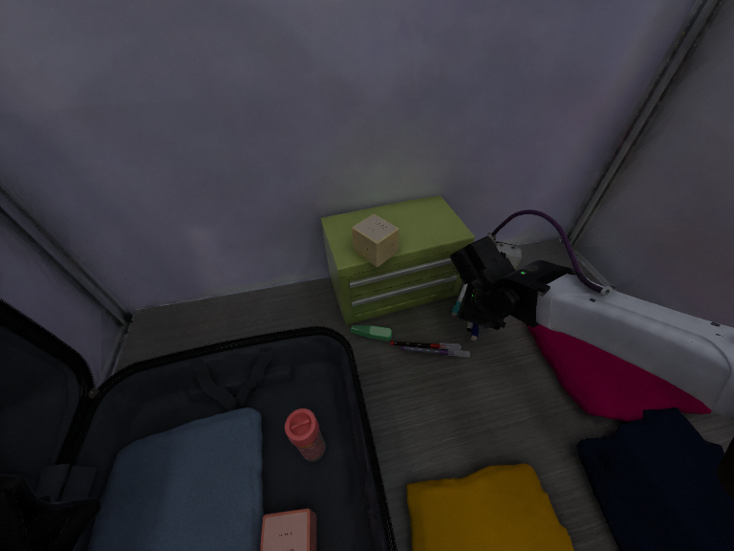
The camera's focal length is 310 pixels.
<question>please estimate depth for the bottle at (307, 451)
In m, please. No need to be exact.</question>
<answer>0.46 metres</answer>
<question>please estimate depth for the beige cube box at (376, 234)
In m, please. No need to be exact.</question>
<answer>0.54 metres</answer>
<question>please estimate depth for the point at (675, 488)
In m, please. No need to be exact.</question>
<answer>0.46 metres</answer>
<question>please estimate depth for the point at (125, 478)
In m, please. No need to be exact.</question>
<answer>0.45 metres</answer>
